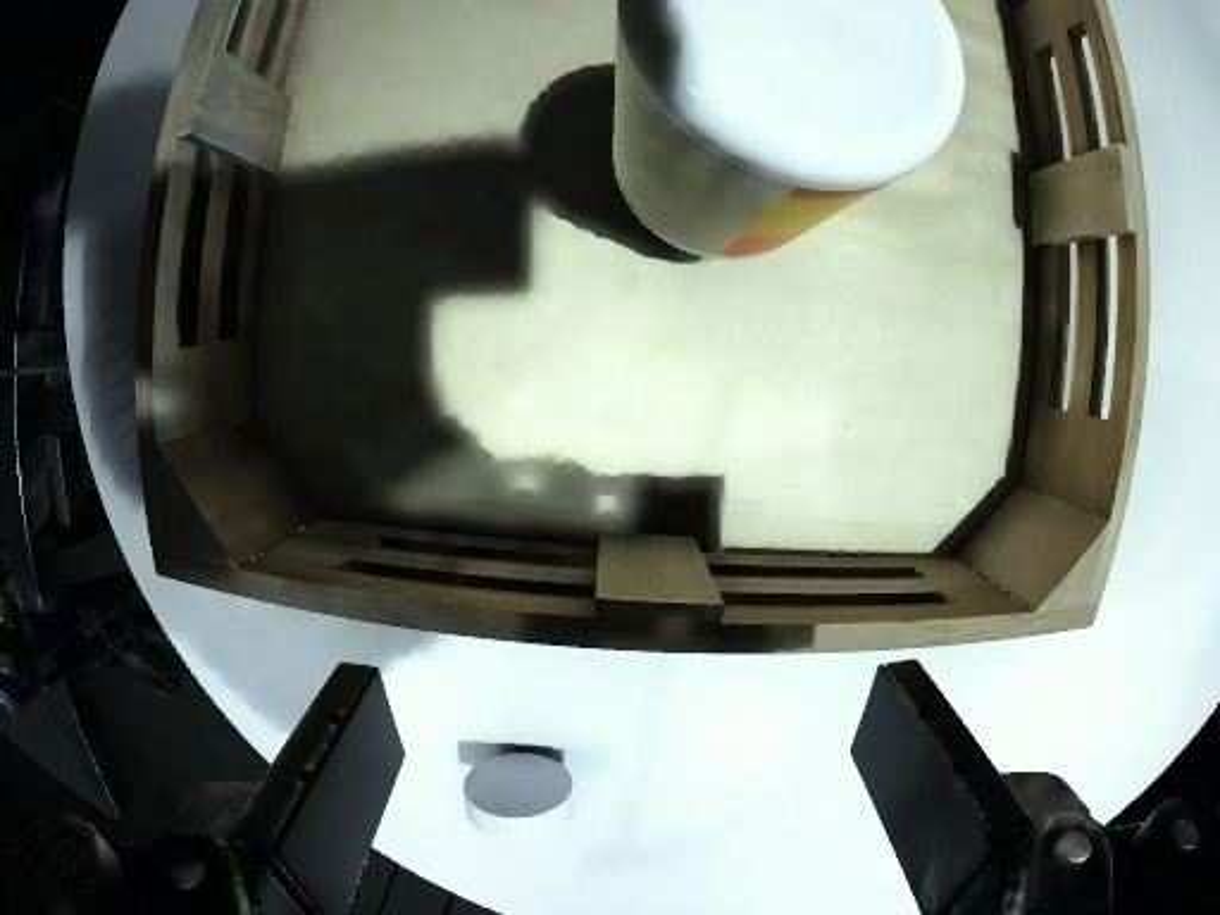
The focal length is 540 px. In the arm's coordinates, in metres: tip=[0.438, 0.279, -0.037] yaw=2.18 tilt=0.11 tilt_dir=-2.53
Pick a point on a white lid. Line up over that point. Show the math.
White lid: at (544, 792)
Going straight down, the gripper lands at: (625, 601)
Gap right in the picture ≈ -0.026 m
Gap up in the picture ≈ -0.090 m
Picture right, in the arm's axes = (cos(yaw), sin(yaw)) = (cos(2.18), sin(2.18)) = (-0.572, 0.820)
Picture up, in the arm's axes = (-sin(yaw), cos(yaw)) = (-0.820, -0.572)
Move = gap right × picture right + gap up × picture up = -0.026 × (-0.572, 0.820) + (-0.090) × (-0.820, -0.572) = (0.089, 0.030) m
New position = tip + move = (0.438, 0.279) + (0.089, 0.030) = (0.527, 0.309) m
Distance to move = √(0.089² + 0.030²) = 0.094 m
Lined up already (within 0.02 m)? 0.094 ≥ 0.02, so no
